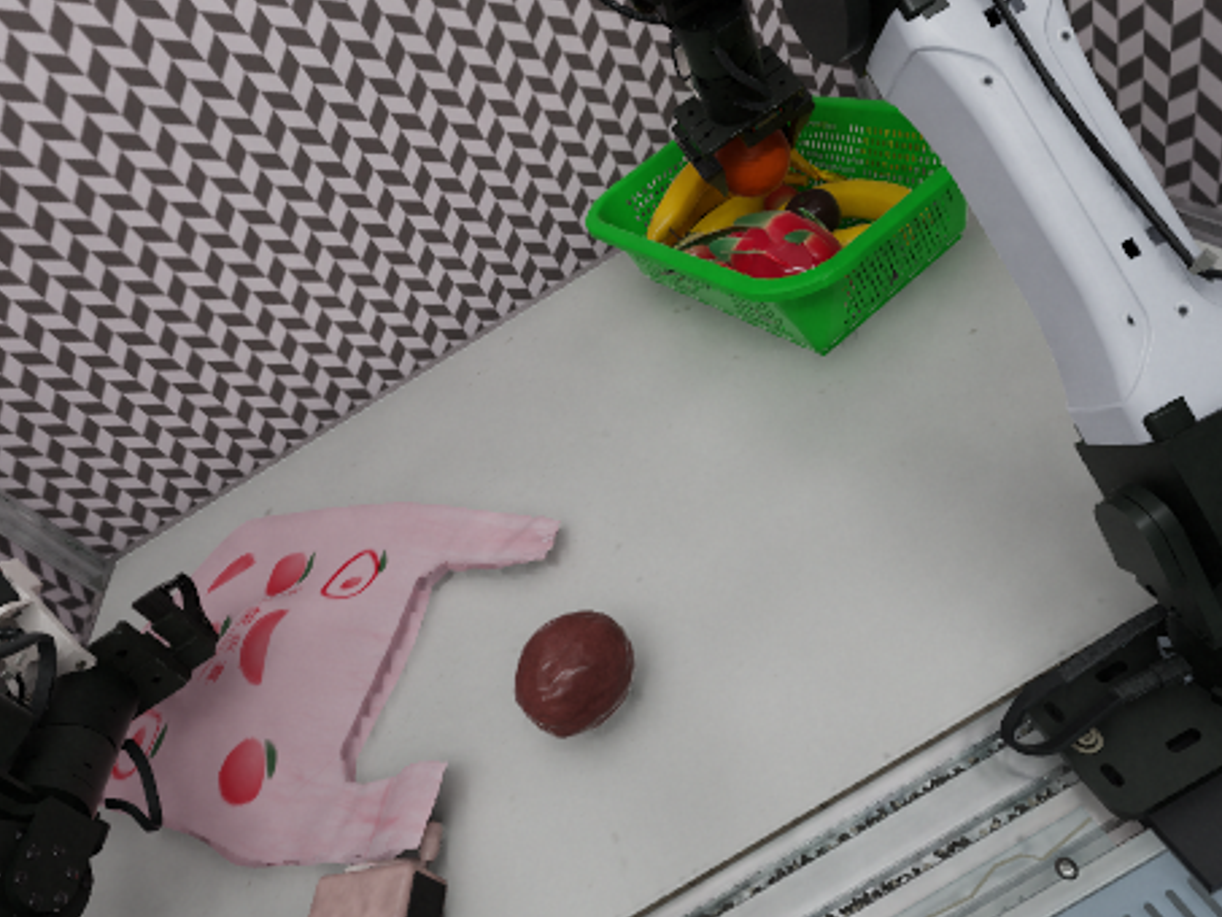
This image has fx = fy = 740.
1.3 in wide hole, the dark reddish-brown fruit at (554, 675) pass or not
True or false? -> False.
When you look at this picture and think about how far things are from the camera, which would you say is nearer, the dark reddish-brown fruit at (554, 675) or the green plastic basket? -> Looks like the dark reddish-brown fruit.
Let me check the distance from the green plastic basket at (805, 306) to the dark reddish-brown fruit at (554, 675). -> 13.6 in
